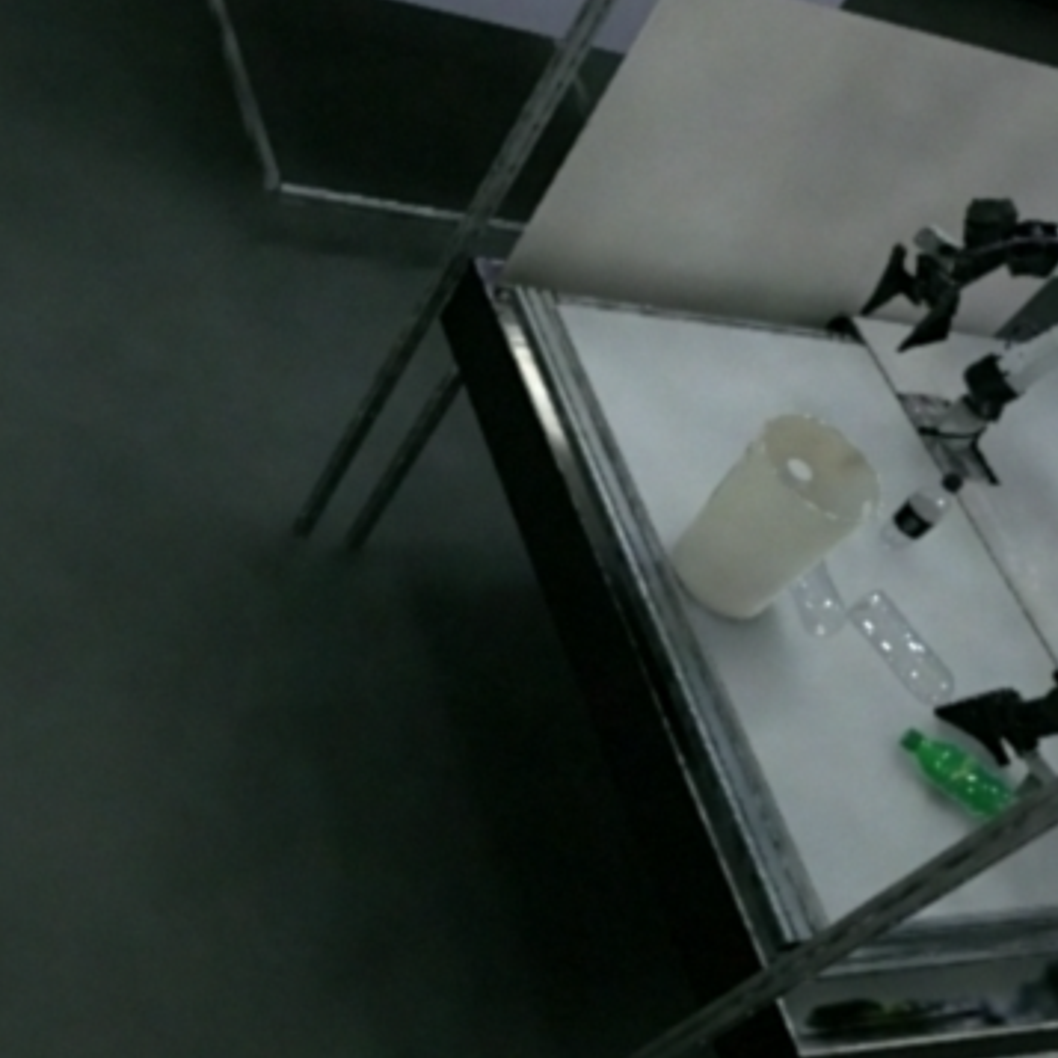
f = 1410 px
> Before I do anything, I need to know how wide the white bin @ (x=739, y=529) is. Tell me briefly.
It measures about 0.17 m.
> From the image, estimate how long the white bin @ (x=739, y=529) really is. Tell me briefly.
I'd put the white bin @ (x=739, y=529) at 0.30 m.
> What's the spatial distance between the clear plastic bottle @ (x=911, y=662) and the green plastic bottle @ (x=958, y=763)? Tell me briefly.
It's about 0.17 m.
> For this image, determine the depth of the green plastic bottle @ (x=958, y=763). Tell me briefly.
It's about 1.94 m away.
